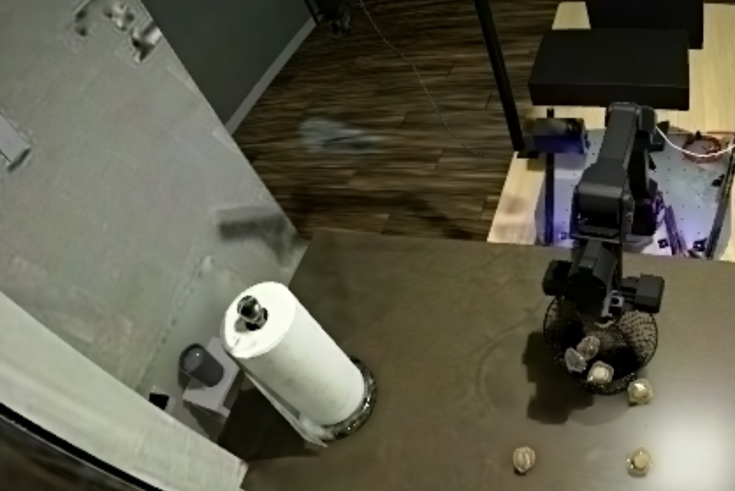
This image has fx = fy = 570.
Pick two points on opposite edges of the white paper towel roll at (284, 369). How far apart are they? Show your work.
True size ≈ 14.5 cm
Edge pixels: (261, 390), (325, 332)
Size in pixels = √((325 - 261)² + (390 - 332)²) = 86 px
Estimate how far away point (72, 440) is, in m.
0.697
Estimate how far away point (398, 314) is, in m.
1.175
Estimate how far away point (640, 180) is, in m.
1.025
